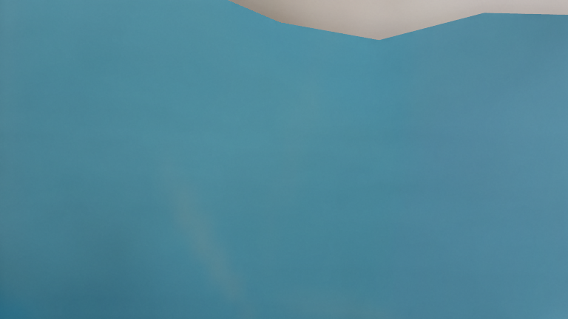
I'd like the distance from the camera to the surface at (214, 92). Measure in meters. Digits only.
0.033
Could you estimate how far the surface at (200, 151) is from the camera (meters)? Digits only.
0.034
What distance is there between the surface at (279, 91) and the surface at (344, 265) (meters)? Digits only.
0.013
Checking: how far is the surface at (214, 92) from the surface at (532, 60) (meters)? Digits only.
0.021
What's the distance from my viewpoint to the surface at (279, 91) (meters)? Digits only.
0.033
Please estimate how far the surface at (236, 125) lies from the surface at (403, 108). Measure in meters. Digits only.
0.011
